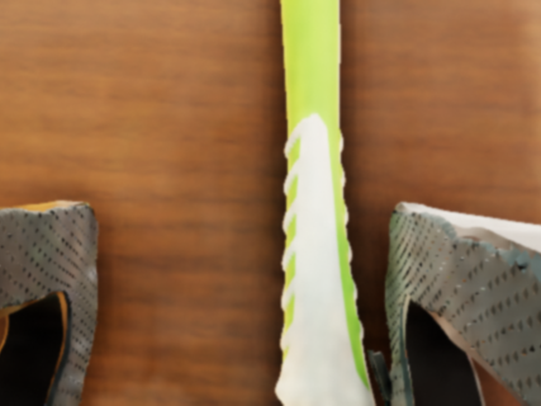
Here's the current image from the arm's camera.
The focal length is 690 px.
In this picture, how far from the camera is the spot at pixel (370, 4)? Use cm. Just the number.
9.9
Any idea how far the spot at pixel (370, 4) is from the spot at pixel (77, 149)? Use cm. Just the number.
4.7
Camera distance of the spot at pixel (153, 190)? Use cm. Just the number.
9.5
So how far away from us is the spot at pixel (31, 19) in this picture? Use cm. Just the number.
9.9
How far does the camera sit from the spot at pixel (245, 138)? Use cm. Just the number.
9.6
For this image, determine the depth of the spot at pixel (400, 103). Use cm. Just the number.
9.7
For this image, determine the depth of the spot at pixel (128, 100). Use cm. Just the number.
9.7
